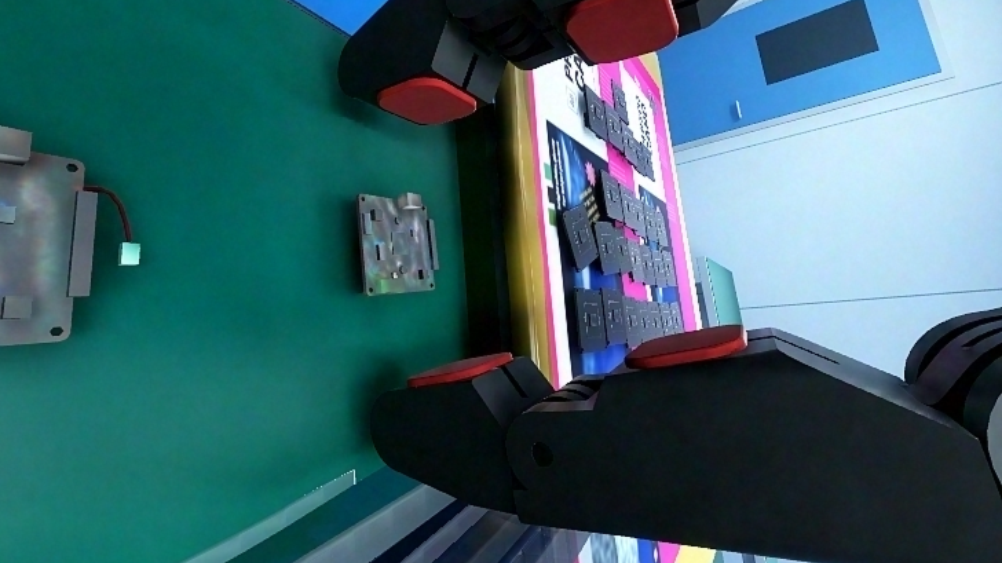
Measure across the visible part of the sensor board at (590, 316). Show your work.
True size ~ 3.8 cm
Edges: (590, 289), (590, 352)
Size in the image = 352 - 289 = 63 px
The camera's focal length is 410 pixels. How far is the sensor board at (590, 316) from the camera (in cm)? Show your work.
Depth = focal length * true size / size in the image = 410 * 3.8 / 63 = 24.7 cm
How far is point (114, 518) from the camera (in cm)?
9.5
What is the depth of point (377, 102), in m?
0.152
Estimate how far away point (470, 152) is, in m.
0.236
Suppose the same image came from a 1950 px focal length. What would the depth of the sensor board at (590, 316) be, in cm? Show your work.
Depth = focal length * true size / size in the image = 1950 * 3.8 / 63 = 117.6 cm
